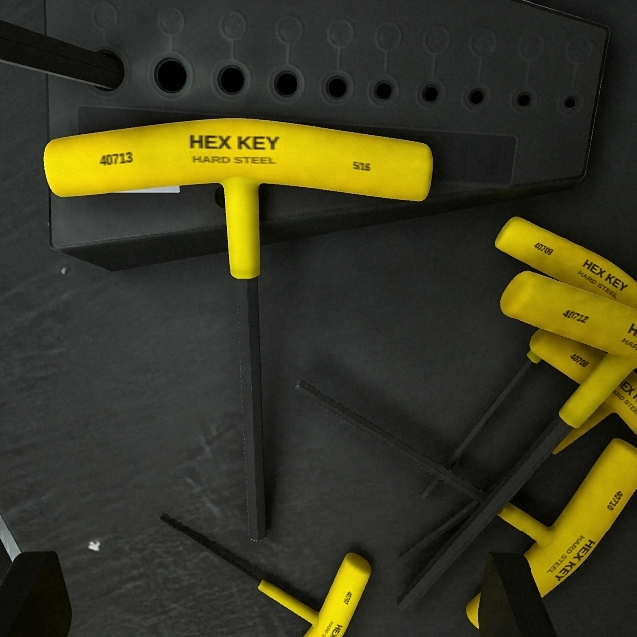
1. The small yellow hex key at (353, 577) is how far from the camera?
Estimated at 27.1 centimeters.
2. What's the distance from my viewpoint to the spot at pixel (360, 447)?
It's 27.0 centimeters away.
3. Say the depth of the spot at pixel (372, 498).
The camera is 27.4 centimeters from the spot at pixel (372, 498).
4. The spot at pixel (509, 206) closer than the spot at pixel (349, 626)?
Yes.
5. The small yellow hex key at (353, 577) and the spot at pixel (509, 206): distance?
Approximately 17.4 centimeters.
